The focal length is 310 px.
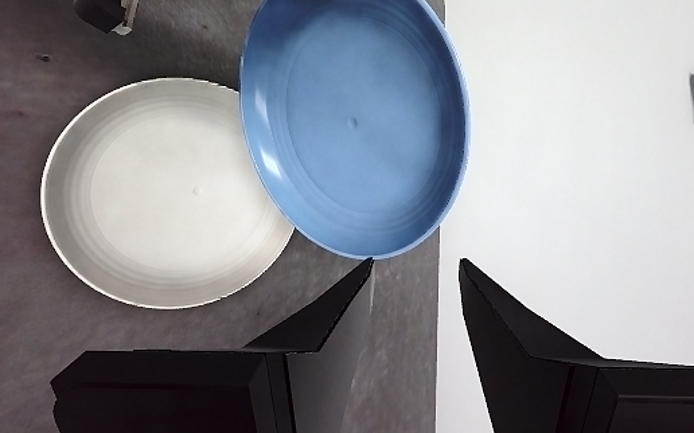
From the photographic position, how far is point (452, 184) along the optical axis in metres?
0.175

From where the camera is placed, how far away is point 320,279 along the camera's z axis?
1.455ft

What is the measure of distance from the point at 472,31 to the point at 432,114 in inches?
25.13

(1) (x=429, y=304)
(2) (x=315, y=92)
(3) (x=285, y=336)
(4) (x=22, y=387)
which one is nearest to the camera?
(3) (x=285, y=336)

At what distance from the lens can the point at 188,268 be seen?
32.6 centimetres

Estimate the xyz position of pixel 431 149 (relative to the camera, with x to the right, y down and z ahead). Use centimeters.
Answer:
(5.9, -4.5, 18.8)

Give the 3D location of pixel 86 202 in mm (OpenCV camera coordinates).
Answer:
(-180, -17, 273)

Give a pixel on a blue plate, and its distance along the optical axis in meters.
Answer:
(334, 71), 0.217 meters

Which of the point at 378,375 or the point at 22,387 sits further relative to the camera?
the point at 378,375

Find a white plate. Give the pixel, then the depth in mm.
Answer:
(131, 215), 292 mm

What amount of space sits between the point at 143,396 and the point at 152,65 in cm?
31.8

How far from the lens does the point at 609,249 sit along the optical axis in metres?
0.455

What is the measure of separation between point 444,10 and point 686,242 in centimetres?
69.8

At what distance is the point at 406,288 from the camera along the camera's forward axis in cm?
59.6

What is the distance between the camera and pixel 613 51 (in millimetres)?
431

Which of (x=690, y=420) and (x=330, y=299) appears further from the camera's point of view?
(x=330, y=299)

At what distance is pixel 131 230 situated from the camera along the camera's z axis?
0.293 m

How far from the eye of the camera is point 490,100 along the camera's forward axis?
0.599m

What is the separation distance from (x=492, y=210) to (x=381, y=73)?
0.511m
